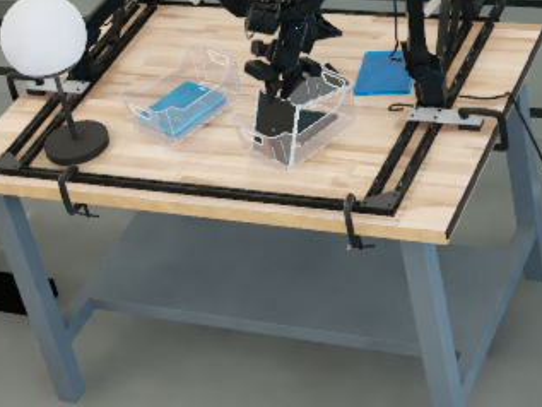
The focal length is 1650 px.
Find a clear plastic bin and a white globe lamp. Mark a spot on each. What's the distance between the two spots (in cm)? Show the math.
Clear plastic bin: pixel (163, 127), depth ≈ 377.9 cm
White globe lamp: pixel (55, 45), depth ≈ 364.2 cm
Difference in the image plane ≈ 29.4 cm
Depth difference = 377.9 − 364.2 = 13.7 cm
Total distance = √(difference in the image plane² + depth difference²) = √(29.4² + 13.7²) = 32.4 cm
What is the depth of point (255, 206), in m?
3.564
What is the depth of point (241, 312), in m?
4.132
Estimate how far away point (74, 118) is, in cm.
399.6
